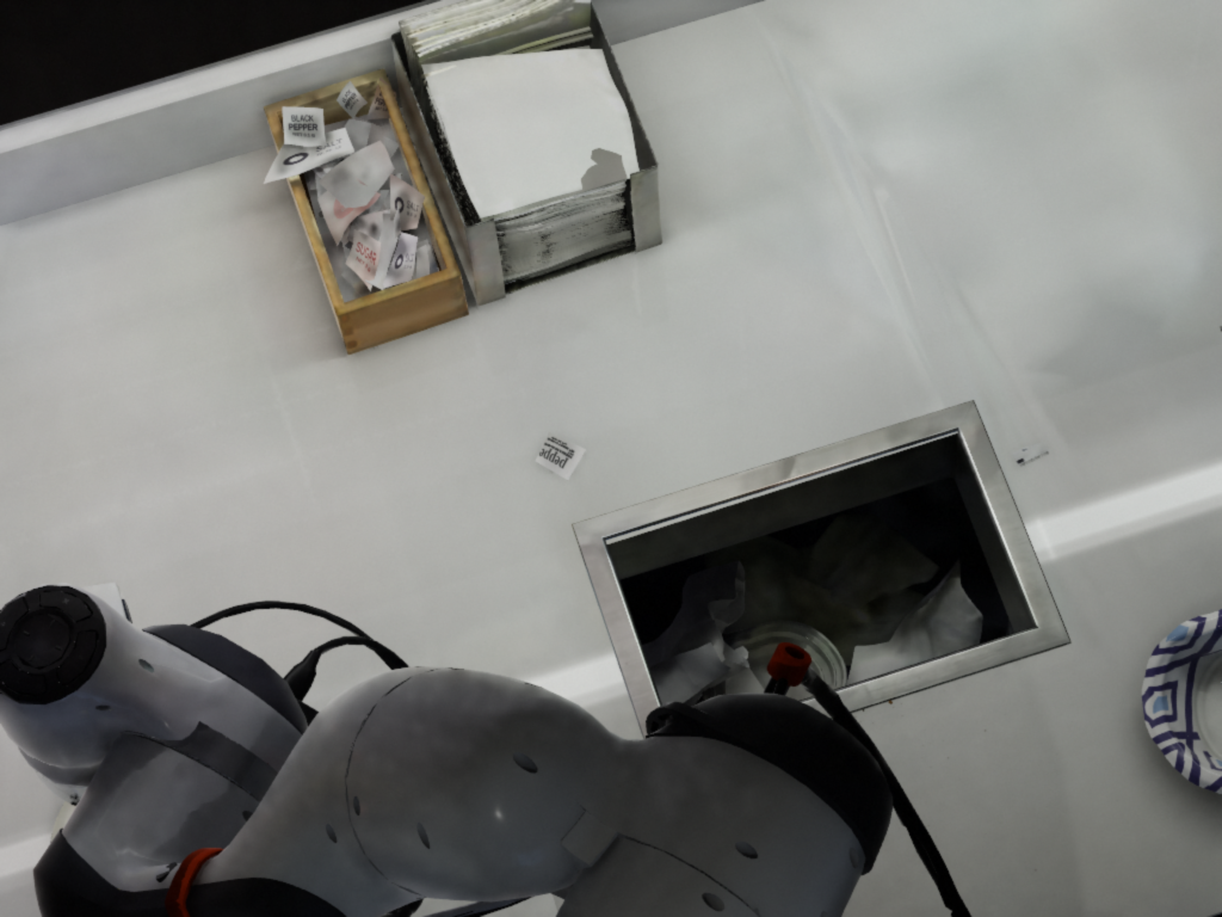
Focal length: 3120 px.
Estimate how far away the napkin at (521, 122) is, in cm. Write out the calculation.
Real size: about 12.2 cm
Opposite edges: (448, 142), (620, 96)
Size in pixels = sqrt((620 - 448)^2 + (142 - 96)^2) = 178 px
Distance from the camera = focal length * real size / size in pixels = 3120 * 12.2 / 178 = 213.8 cm
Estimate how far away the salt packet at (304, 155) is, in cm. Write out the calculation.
Real size: about 5.7 cm
Opposite edges: (272, 165), (350, 142)
Size in pixels = sqrt((350 - 272)^2 + (165 - 142)^2) = 81 px
Distance from the camera = focal length * real size / size in pixels = 3120 * 5.7 / 81 = 219.6 cm
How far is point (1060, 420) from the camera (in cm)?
213.6
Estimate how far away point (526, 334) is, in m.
2.185
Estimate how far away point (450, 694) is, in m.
1.447
